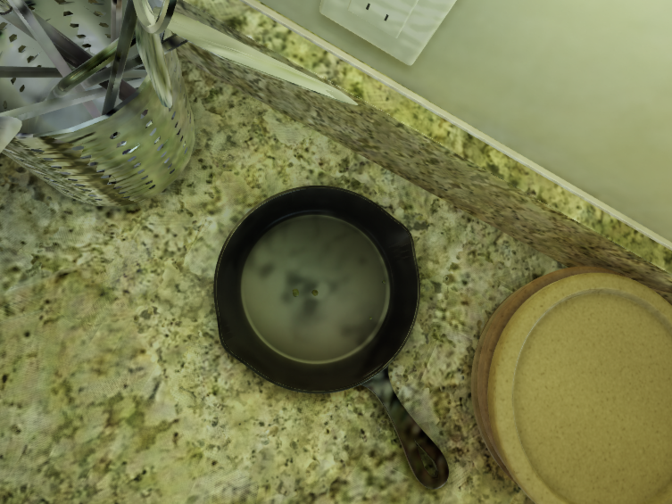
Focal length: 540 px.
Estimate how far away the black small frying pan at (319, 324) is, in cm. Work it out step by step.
Physical size ≈ 13.4 cm
Edges: (234, 358), (412, 331)
Apparent size = √((412 - 234)² + (358 - 331)²) = 180 px
Distance from the camera = focal length · physical size / apparent size = 540 · 13.4 / 180 = 40.2 cm
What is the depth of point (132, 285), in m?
0.412
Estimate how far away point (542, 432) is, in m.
0.398
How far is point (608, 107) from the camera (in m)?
0.314
